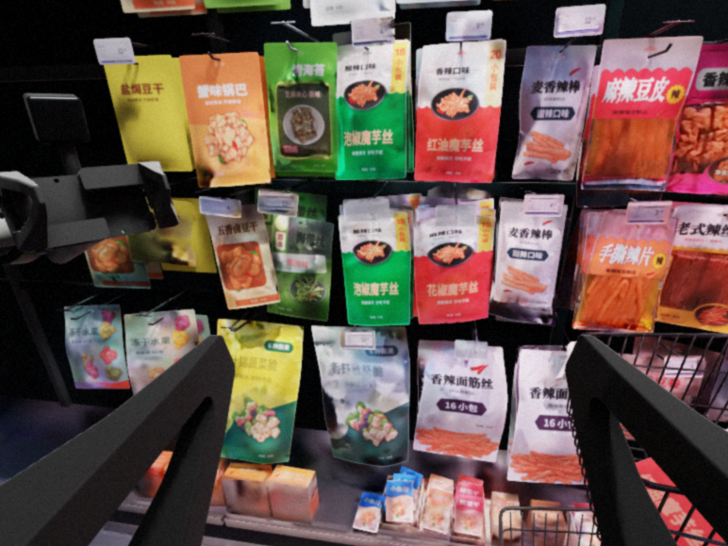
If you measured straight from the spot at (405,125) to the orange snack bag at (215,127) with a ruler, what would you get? About 16.1 inches apart.
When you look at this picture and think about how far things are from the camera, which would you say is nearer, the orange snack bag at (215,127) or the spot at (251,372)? Should be the orange snack bag at (215,127).
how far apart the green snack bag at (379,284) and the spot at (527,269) Roughly 13.7 inches.
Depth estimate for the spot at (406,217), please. It's about 36.9 inches away.
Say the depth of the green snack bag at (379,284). That's 39.2 inches.
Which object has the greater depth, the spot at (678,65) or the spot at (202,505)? The spot at (678,65), by depth.
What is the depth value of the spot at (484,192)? 43.9 inches, roughly.
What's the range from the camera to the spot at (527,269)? It's about 37.2 inches away.
